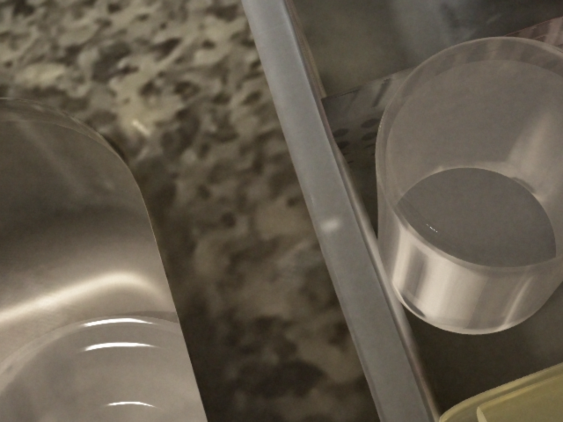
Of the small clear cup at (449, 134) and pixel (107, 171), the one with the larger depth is pixel (107, 171).
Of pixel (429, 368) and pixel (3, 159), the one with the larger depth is pixel (3, 159).
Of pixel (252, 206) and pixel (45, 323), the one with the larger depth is pixel (45, 323).
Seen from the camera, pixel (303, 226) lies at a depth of 30.2 centimetres.
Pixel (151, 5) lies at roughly 34.3 centimetres from the camera.
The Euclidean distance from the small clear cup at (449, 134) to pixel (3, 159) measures 26.7 centimetres.
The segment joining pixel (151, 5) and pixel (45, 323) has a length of 24.5 centimetres.
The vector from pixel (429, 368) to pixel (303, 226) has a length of 7.1 centimetres.
